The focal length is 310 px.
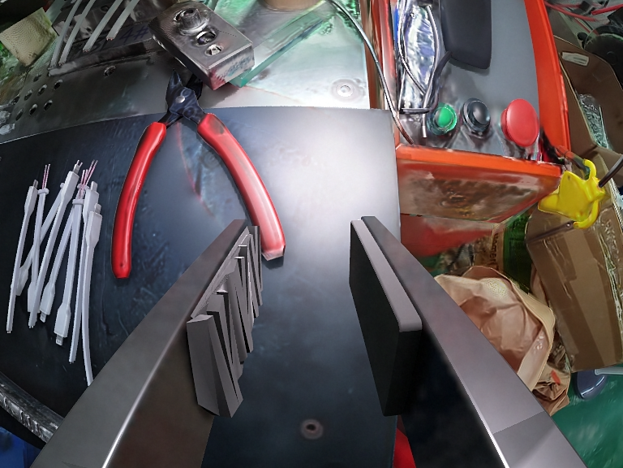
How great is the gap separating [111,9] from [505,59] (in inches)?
14.42

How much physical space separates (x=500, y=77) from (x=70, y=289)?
406 millimetres

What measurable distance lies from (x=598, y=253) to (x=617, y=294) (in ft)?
0.364

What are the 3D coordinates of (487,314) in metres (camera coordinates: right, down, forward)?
(0.381, 0.174, 0.581)

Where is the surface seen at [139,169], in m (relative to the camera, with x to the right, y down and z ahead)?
(-0.109, -0.041, 0.173)

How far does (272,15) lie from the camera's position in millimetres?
219

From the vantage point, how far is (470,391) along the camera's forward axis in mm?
24

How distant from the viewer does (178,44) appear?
171 millimetres

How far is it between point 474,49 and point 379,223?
0.842 feet

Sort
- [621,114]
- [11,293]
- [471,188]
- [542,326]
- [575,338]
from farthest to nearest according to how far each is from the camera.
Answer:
[621,114], [575,338], [542,326], [471,188], [11,293]

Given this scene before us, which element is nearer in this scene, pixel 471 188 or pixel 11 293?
pixel 11 293

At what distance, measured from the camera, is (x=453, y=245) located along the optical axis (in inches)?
24.48

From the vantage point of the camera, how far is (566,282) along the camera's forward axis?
1.565 feet

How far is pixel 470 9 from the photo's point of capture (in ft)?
0.706

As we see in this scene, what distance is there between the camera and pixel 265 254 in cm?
16.3

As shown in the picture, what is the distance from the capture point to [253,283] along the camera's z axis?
0.071 m

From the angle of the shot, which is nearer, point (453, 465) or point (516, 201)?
point (453, 465)
